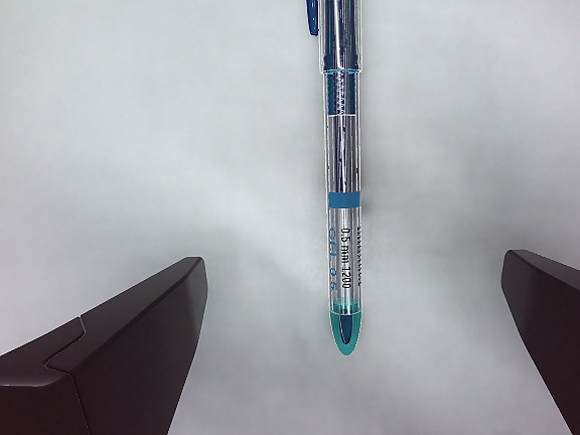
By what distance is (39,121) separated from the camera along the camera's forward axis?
0.468ft

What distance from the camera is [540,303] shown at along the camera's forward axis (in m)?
0.09

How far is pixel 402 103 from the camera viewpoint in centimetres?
13.4

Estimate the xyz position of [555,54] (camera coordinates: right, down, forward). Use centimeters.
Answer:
(7.8, -4.8, 12.9)

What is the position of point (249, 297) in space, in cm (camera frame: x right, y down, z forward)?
(-1.3, 2.6, 14.7)

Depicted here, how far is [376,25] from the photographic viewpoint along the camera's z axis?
131 mm

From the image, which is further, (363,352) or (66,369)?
(363,352)

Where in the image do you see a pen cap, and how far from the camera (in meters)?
(336, 31), 0.121 meters

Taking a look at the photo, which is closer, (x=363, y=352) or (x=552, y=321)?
(x=552, y=321)

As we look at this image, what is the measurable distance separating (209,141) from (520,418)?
0.14 metres

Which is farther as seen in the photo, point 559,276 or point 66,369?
point 559,276

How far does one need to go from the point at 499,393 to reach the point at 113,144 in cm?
14.7

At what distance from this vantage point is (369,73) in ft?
0.44

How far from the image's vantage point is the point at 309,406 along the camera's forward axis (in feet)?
0.50

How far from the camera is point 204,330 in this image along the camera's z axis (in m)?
0.15

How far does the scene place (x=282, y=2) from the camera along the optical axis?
0.434 feet

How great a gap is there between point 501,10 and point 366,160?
0.190 ft
